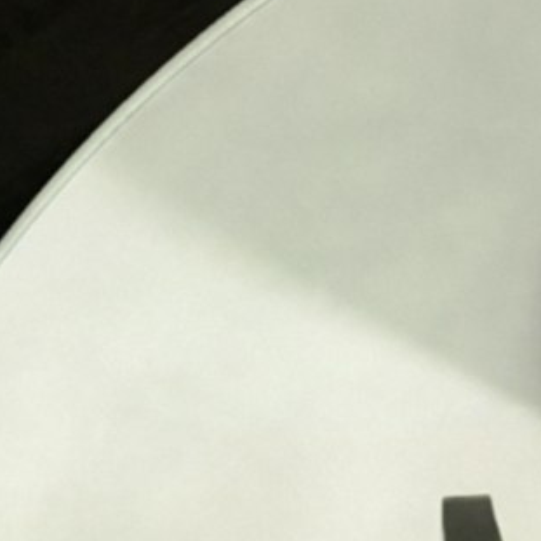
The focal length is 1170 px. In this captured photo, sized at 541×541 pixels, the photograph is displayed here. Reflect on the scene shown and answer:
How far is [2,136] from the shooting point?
103.0cm

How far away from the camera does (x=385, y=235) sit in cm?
25.8

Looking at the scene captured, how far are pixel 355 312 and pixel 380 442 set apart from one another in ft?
0.104

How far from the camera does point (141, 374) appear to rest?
10.66 inches

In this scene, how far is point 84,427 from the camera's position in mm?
275

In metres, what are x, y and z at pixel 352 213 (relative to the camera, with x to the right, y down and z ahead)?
(0.018, -0.013, 0.258)

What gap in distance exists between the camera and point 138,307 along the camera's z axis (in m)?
0.267

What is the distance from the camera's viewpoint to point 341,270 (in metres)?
0.261

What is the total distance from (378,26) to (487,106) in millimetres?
29

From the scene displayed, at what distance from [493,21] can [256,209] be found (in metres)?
0.064

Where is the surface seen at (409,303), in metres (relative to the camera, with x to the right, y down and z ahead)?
(0.031, 0.007, 0.261)

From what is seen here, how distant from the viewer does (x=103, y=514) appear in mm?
279

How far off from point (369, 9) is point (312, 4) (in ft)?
0.040

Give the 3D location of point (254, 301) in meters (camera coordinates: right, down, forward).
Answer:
(-0.003, 0.007, 0.264)

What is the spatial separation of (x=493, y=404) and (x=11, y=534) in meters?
0.119

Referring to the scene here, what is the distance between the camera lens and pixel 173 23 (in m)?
0.996

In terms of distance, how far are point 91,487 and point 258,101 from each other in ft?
0.325

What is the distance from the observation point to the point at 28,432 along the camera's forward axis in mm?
277
